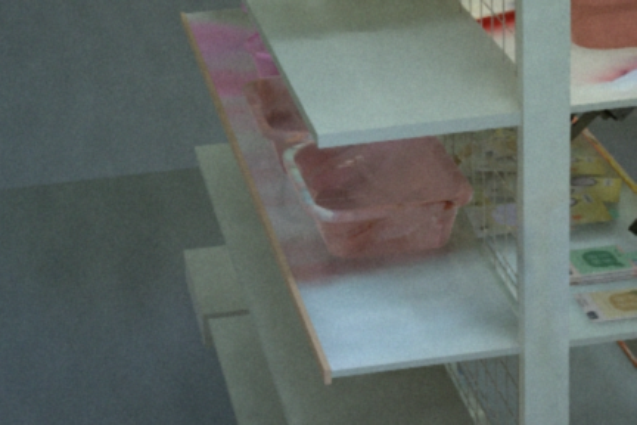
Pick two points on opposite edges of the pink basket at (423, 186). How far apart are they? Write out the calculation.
Actual size ≈ 27.7 cm
Edges: (300, 201), (473, 192)
Size in the image = √((473 − 300)² + (201 − 192)²) = 173 px
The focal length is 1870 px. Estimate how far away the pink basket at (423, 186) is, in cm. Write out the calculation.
Distance from the camera = focal length × actual size ÷ size in the image = 1870 × 27.7 ÷ 173 = 299.4 cm
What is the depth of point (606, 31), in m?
2.77
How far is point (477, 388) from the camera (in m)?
3.21
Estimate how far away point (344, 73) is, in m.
2.78
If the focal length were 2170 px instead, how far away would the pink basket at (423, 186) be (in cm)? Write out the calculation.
Distance from the camera = focal length × actual size ÷ size in the image = 2170 × 27.7 ÷ 173 = 347.5 cm
